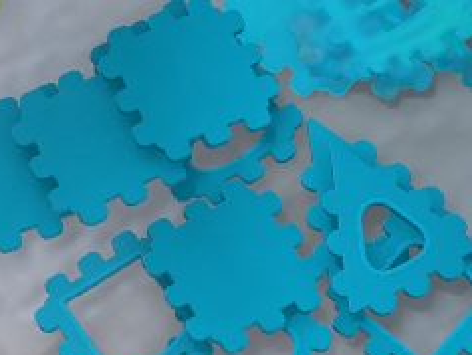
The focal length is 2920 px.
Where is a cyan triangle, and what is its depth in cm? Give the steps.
Pixel: (439, 248)
Endpoints: (333, 293), (406, 193)
Span in the image = √((406 - 333)² + (293 - 193)²) = 124 px
Physical span ≈ 4.5 cm
Depth = focal length × physical span / span in the image = 2920 × 4.5 / 124 = 106.0 cm
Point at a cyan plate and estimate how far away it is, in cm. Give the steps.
Pixel: (110, 161)
Endpoints: (59, 79), (129, 206)
Span in the image = √((129 - 59)² + (206 - 79)²) = 145 px
Physical span ≈ 5.4 cm
Depth = focal length × physical span / span in the image = 2920 × 5.4 / 145 = 108.7 cm
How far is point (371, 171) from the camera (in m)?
1.02
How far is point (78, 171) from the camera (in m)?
1.03
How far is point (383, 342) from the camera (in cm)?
101.1
